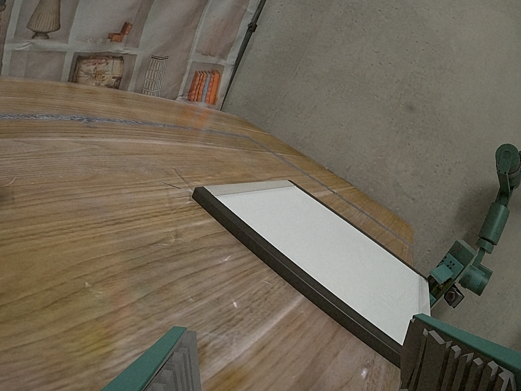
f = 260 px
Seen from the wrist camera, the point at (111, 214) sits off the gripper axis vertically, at 49 mm up.
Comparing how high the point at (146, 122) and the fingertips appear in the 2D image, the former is higher.
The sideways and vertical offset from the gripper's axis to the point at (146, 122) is 212 mm left and 217 mm up.
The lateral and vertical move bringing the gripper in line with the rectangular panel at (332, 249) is 65 mm right and 17 mm up.
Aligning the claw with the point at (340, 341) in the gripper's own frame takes 45 mm right and 45 mm down.
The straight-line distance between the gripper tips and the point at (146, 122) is 439 mm.
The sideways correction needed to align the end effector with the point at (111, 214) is 128 mm left.
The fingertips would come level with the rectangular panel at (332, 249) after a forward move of 205 mm.
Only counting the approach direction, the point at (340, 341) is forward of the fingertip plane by 106 mm.
